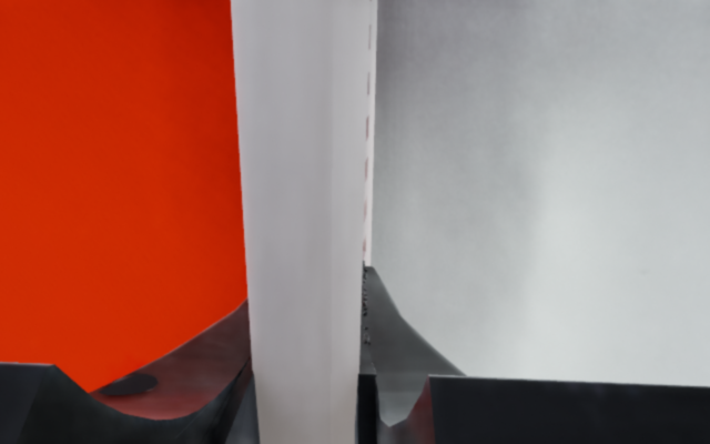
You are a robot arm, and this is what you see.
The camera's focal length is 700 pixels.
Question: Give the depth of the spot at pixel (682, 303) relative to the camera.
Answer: The spot at pixel (682, 303) sits about 6.8 inches away.

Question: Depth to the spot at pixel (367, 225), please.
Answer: About 7.0 inches.

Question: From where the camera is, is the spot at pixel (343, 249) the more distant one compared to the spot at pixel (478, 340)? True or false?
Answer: false

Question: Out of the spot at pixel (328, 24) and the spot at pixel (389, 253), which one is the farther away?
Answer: The spot at pixel (389, 253), by depth.

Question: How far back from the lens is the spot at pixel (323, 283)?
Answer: Approximately 2.9 inches.

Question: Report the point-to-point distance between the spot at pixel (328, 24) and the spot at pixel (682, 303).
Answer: Roughly 5.6 inches in a straight line.

